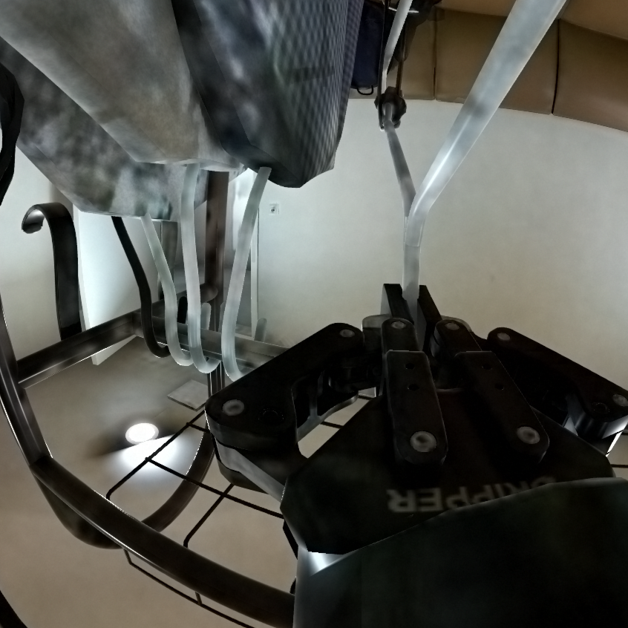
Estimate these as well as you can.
How far away from the viewer does the clothes rack at [106, 531] sit, in cm? Answer in JSON.
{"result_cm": 13.9}
Check whether the distance from the camera to the spot at [80, 112] exceeds 25 centimetres. Answer in JSON.
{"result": false}
Let me know the depth of the spot at [400, 322]. [cm] Answer in JSON.
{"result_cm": 12.2}
I want to know how far the checkered garment at [254, 44] is from the clothes rack at [106, 531]. [cm] Answer in JSON.
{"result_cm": 23.5}
How far from the camera would you say the checkered garment at [254, 44] is, in cm? Answer in JSON.
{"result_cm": 12.3}
The spot at [422, 280] nearer to the lens than the spot at [217, 14]? Answer in JSON.
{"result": false}
